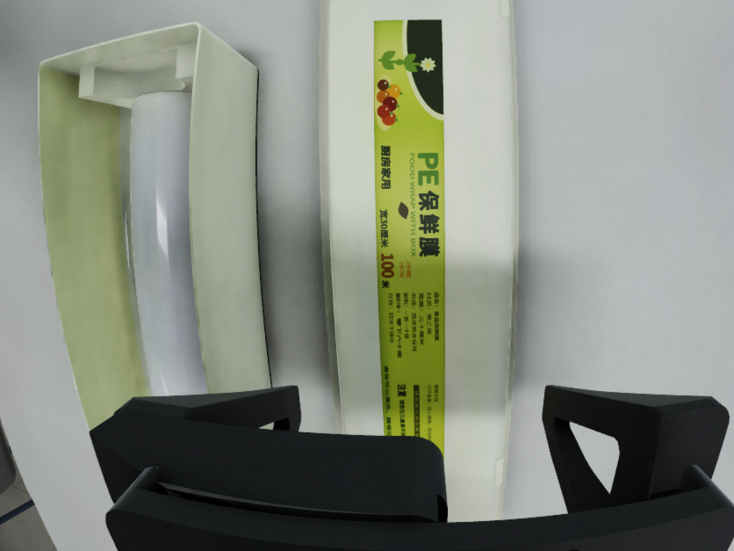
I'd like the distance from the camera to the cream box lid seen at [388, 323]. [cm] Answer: 19 cm
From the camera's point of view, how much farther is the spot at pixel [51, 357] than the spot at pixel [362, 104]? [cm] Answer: 8 cm
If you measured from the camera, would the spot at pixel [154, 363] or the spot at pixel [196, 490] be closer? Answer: the spot at pixel [196, 490]
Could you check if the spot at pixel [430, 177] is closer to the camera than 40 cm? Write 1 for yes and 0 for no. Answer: 1
